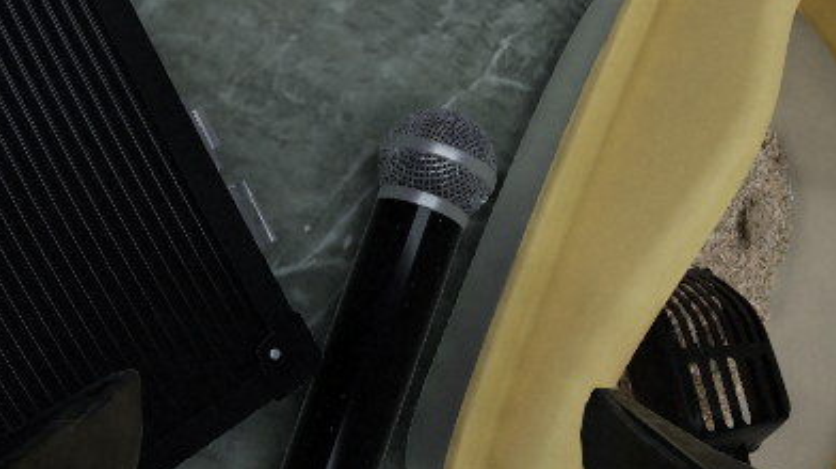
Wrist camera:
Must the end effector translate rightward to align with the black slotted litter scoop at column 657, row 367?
Yes
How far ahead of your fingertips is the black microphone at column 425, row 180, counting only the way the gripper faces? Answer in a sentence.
That'd be 15.7 cm.
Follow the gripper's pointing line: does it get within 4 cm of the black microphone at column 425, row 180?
No
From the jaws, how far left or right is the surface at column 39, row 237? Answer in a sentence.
That's 10.1 cm left.
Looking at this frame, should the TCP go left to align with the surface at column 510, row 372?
No
